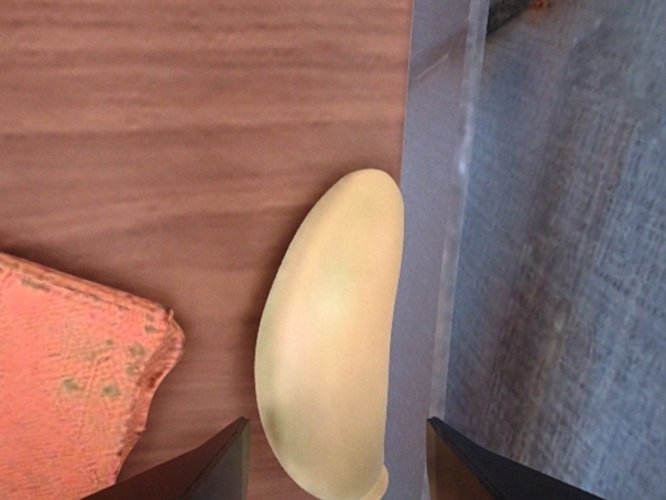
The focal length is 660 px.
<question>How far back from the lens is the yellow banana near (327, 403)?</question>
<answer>Somewhere near 14.8 cm.</answer>
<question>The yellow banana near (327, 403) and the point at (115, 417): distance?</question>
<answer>Close to 5.6 cm.</answer>
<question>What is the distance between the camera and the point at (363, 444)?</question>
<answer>About 15.5 cm from the camera.</answer>
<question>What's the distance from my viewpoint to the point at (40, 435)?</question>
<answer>About 16.1 cm from the camera.</answer>
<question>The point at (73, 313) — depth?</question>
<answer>15.0 cm or so.</answer>
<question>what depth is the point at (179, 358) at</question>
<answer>Depth: 16.7 cm.</answer>
